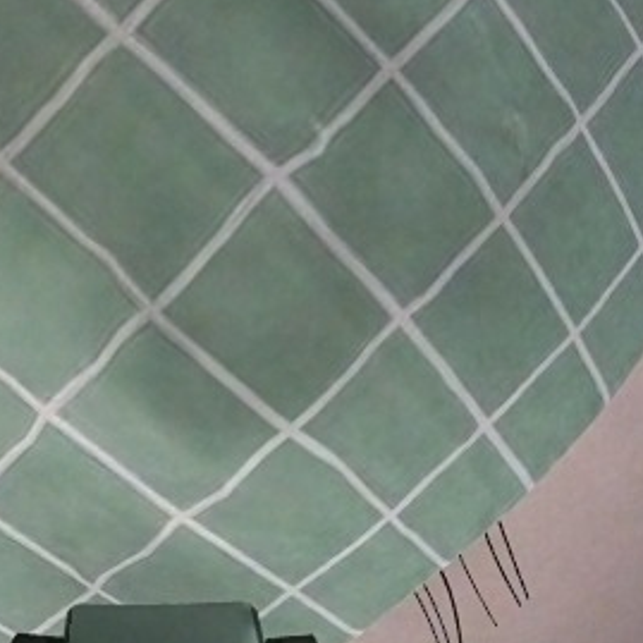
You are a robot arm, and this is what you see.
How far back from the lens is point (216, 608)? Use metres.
0.078 metres
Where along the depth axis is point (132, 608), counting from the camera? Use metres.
0.075 metres
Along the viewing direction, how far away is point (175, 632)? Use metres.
0.072 metres
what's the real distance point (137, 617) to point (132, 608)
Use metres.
0.002 metres
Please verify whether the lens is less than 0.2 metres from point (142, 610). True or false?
true
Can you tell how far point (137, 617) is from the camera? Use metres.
0.073 metres
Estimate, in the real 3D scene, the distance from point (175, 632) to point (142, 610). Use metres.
0.007 metres
